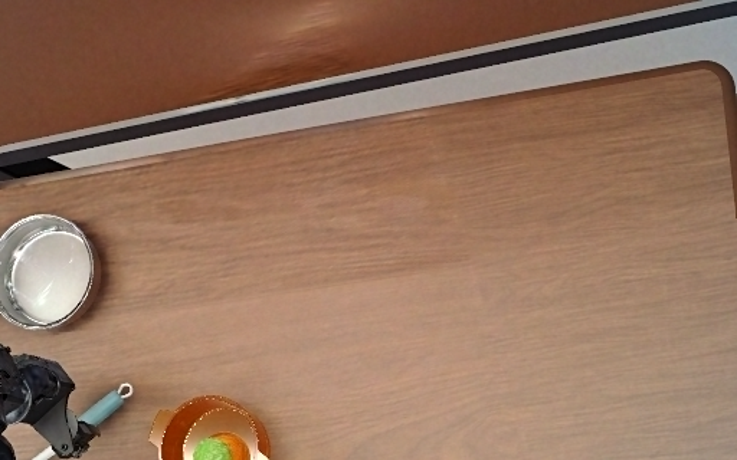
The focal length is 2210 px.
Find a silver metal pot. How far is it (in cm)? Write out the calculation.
Location: (48, 275)
Edge pixels: (50, 214), (50, 327)
Apparent span = 327 - 214 = 113 px
True span ≈ 9.4 cm
Depth = focal length * true span / apparent span = 2210 * 9.4 / 113 = 183.8 cm
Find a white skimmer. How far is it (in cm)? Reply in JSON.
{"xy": [111, 400], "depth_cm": 179.3}
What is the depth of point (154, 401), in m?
1.794
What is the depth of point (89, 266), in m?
1.832
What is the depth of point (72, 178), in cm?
185.3
